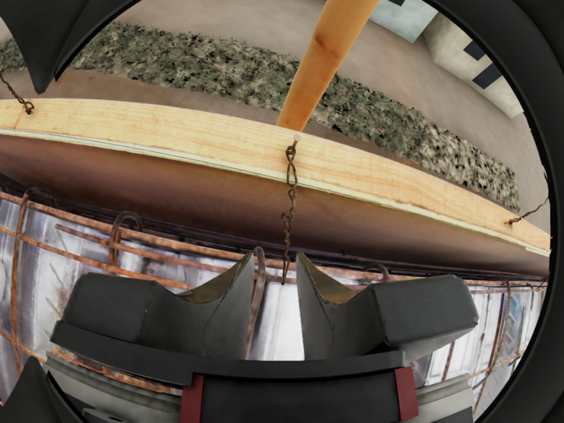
Q1. closest to cam between pixel 487,258 and the dark wire tie at 291,147?
A1. dark wire tie at 291,147

Q2. closest to cam between pixel 73,121 and pixel 61,367?
A2. pixel 61,367

Q3. closest to cam between pixel 403,186 and pixel 152,404?
A3. pixel 152,404

Q4. closest to cam between pixel 493,314 and pixel 30,130?
A4. pixel 30,130

